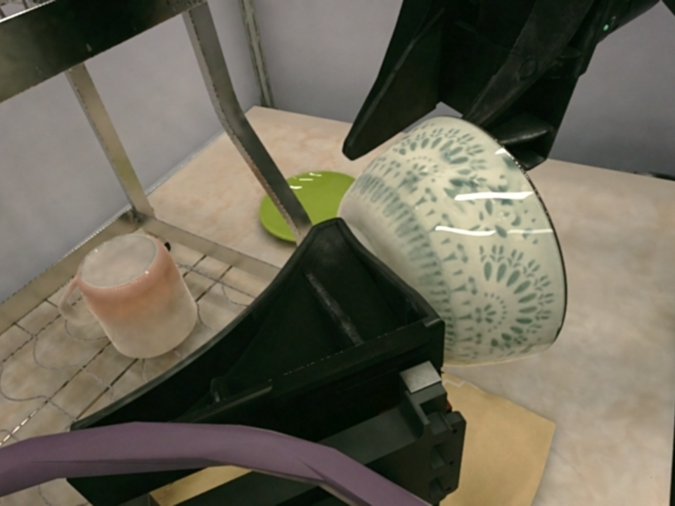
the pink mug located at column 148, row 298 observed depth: 43 cm
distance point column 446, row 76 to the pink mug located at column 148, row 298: 30 cm
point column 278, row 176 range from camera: 43 cm
